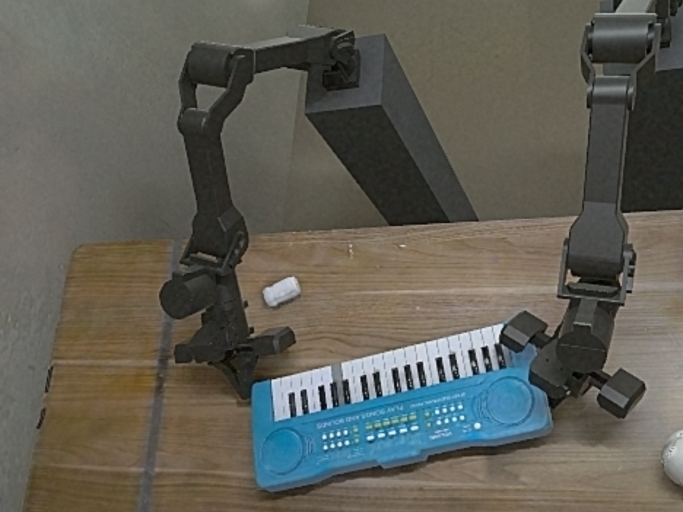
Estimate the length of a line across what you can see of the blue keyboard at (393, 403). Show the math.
Real size: about 16.3 cm
Opposite edges: (383, 353), (406, 463)
Apparent size = sqrt((406 - 383)^2 + (463 - 353)^2) = 112 px
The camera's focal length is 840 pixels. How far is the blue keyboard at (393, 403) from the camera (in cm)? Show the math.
Distance from the camera = focal length * real size / apparent size = 840 * 16.3 / 112 = 122.2 cm
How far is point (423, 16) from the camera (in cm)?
251.3
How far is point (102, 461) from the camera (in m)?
1.36
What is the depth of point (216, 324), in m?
1.23
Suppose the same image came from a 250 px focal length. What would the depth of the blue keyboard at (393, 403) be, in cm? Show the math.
Distance from the camera = focal length * real size / apparent size = 250 * 16.3 / 112 = 36.4 cm
